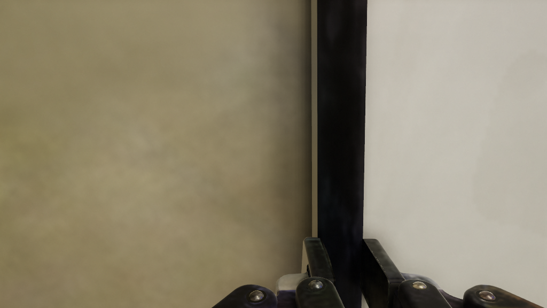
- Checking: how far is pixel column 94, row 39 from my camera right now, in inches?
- about 6.7 in
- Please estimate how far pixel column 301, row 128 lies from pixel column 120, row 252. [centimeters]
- about 10.4 cm
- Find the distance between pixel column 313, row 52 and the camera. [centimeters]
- about 15.9 cm
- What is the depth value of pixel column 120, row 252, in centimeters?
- about 18.7 cm
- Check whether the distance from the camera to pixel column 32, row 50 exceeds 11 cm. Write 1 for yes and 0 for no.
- 1
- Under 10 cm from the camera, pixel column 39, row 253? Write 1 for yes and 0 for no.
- 0
